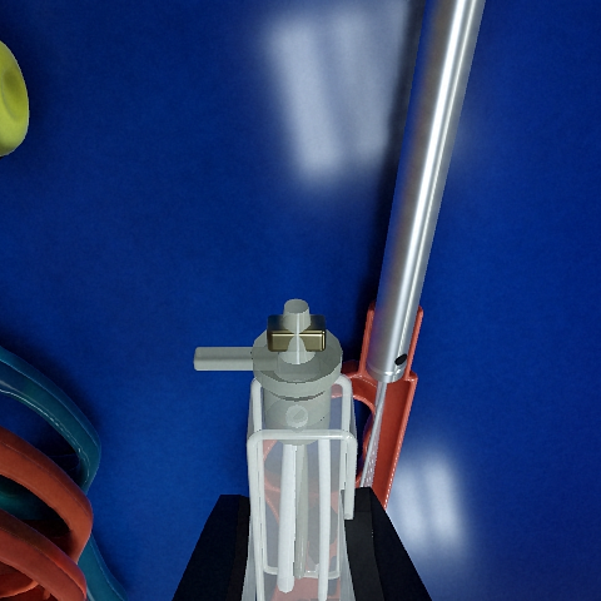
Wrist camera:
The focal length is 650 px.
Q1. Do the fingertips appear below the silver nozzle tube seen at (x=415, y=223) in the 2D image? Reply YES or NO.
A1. YES

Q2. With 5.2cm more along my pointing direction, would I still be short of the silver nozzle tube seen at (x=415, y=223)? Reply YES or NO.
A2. NO

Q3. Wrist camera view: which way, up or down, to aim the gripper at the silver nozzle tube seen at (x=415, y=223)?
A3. up

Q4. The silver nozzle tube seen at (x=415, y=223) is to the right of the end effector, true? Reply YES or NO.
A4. YES

